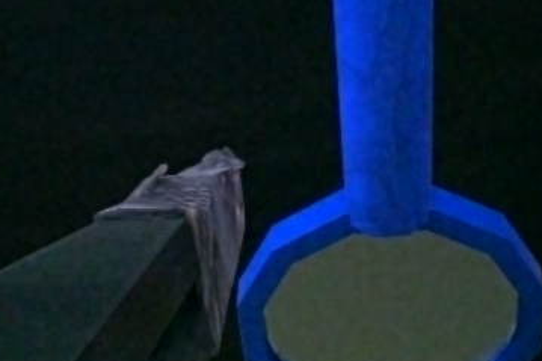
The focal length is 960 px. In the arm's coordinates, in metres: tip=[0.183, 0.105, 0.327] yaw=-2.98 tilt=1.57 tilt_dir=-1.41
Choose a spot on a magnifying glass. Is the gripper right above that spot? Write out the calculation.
Magnifying glass: pixel (414, 293)
Spot straight below the gripper: below the picture
Gap right in the picture ≈ 0.004 m
Gap up in the picture ≈ 0.019 m
Picture right, in the arm's axes = (cos(yaw), sin(yaw)) = (cos(-2.98), sin(-2.98)) = (-0.987, -0.161)
Picture up, in the arm's axes = (-sin(yaw), cos(yaw)) = (0.161, -0.987)
Move = gap right · picture right + gap up · picture up = 0.004 · (-0.987, -0.161) + 0.019 · (0.161, -0.987) = (-0.001, -0.019) m
Target = tip + move = (0.183, 0.105) + (-0.001, -0.019) = (0.182, 0.086) m
Length of the move = √((-0.001)² + (-0.019)²) = 0.019 m
Lined up (within 0.02 m)? 0.019 < 0.02, so yes
